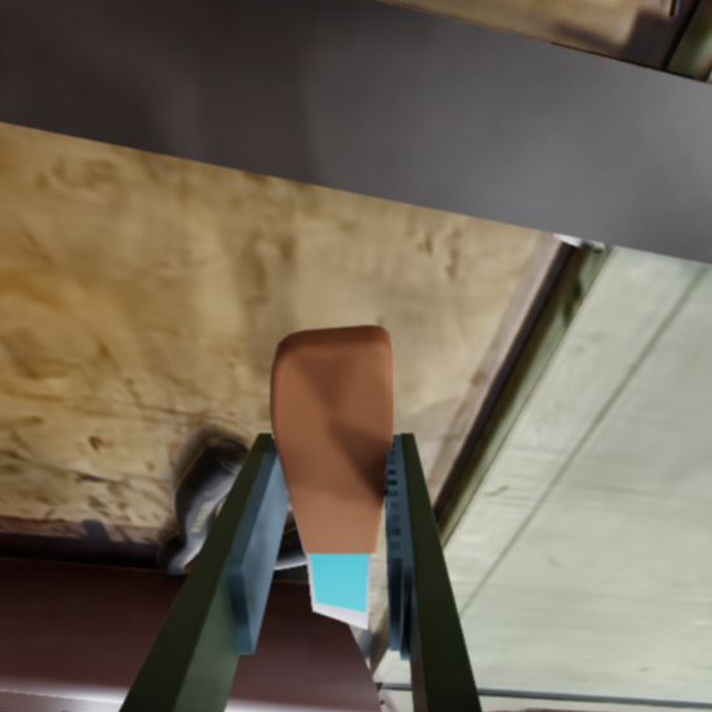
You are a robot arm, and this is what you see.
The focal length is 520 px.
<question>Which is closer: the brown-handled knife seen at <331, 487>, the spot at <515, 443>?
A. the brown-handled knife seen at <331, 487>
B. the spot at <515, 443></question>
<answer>A</answer>
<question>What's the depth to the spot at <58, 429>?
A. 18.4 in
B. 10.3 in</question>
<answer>B</answer>
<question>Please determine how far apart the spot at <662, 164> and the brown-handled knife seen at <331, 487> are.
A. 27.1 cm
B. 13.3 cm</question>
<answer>B</answer>
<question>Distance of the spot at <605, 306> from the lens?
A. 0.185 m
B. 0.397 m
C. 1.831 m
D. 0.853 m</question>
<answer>A</answer>
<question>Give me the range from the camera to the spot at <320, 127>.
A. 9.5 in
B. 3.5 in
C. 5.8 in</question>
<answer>C</answer>
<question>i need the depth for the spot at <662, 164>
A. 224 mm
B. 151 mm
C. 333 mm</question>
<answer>B</answer>
